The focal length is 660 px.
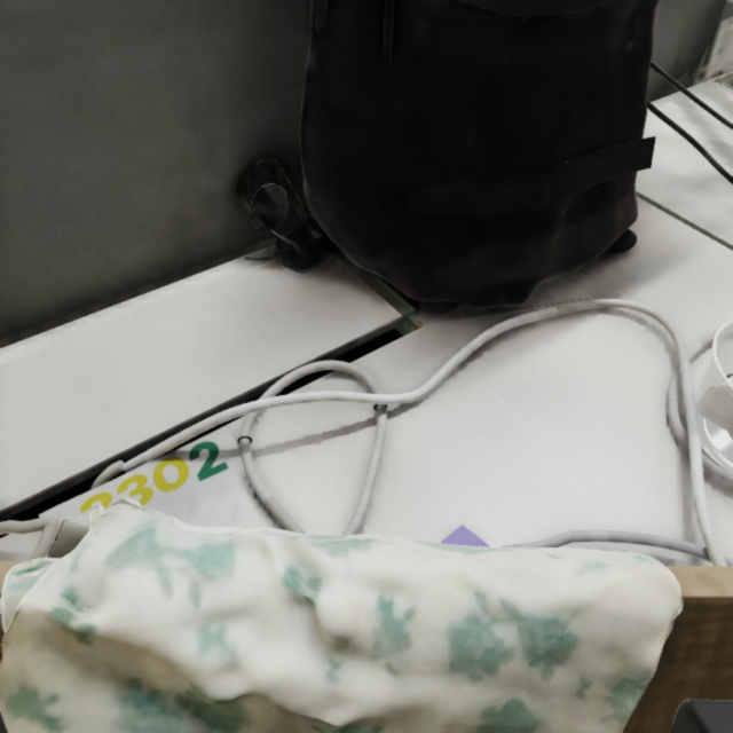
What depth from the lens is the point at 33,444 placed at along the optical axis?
1.520 ft

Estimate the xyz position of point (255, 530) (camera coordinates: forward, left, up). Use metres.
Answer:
(0.142, 0.024, -0.035)

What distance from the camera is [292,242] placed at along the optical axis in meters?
0.61

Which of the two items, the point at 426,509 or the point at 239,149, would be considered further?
the point at 239,149

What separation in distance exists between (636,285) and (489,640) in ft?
1.81

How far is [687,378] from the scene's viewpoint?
50.8 centimetres

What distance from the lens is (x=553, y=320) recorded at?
58.3cm

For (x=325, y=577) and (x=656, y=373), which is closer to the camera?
(x=325, y=577)

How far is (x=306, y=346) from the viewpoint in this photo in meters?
0.54

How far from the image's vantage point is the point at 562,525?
441 millimetres

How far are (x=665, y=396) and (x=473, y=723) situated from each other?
44.6cm

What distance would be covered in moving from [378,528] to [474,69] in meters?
0.33

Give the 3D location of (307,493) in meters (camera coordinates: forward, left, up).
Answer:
(0.448, 0.040, -0.086)

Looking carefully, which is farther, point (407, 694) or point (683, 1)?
point (683, 1)

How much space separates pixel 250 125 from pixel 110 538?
484 mm

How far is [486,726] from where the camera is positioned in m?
0.14

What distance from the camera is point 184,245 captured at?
1.965 feet
